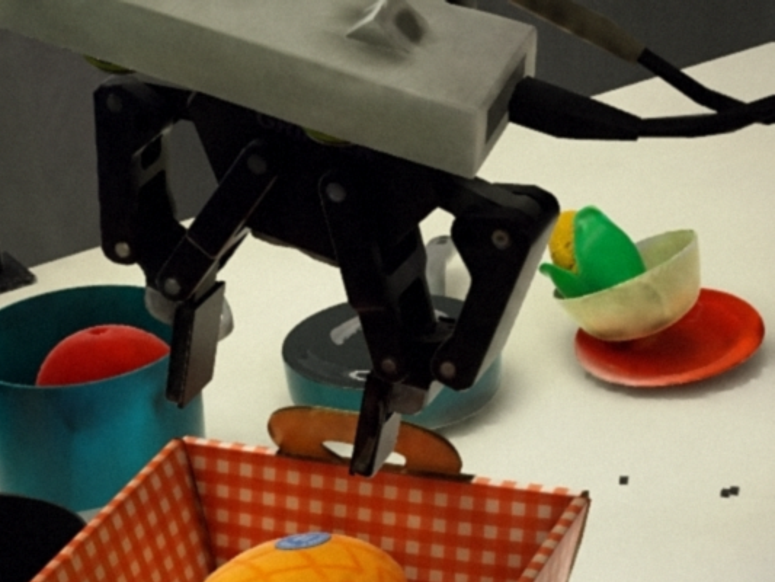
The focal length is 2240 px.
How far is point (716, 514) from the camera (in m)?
1.025
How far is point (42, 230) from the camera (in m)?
1.918
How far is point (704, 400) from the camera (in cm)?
112.3
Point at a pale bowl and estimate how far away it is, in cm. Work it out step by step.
Pixel: (615, 313)
Edge pixels: (580, 326), (700, 256)
Size in the image = sqrt((700 - 580)^2 + (326 - 256)^2) = 139 px
Real size: about 7.1 cm
Depth = focal length * real size / size in the image = 2240 * 7.1 / 139 = 114.4 cm
